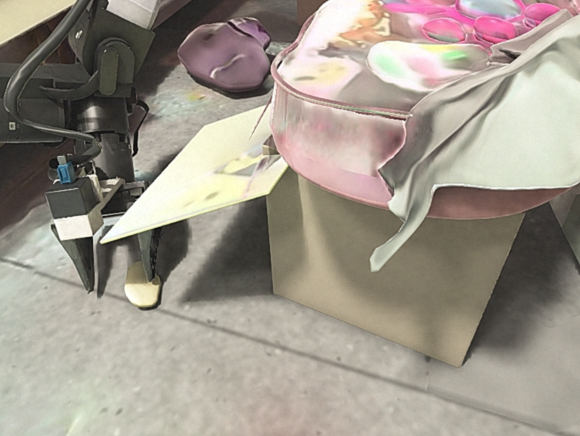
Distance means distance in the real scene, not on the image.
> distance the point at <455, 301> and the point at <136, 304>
30.0 centimetres
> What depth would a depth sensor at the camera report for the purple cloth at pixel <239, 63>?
76.4 centimetres
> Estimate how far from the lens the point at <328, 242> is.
40.6 centimetres
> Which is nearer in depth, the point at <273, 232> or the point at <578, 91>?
the point at <578, 91>
